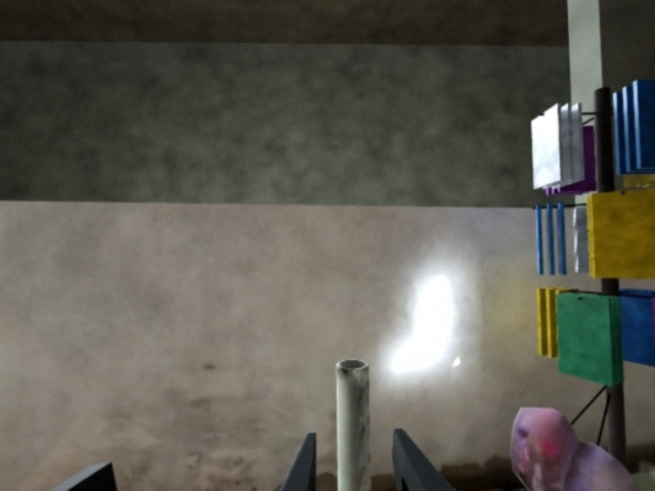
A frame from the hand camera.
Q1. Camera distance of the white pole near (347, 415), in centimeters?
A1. 14.2

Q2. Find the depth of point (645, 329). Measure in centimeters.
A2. 66.5

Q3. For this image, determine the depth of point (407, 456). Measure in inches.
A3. 3.8

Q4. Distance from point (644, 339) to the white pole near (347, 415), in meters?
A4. 0.848

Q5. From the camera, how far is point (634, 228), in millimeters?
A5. 550

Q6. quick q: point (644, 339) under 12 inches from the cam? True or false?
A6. False.

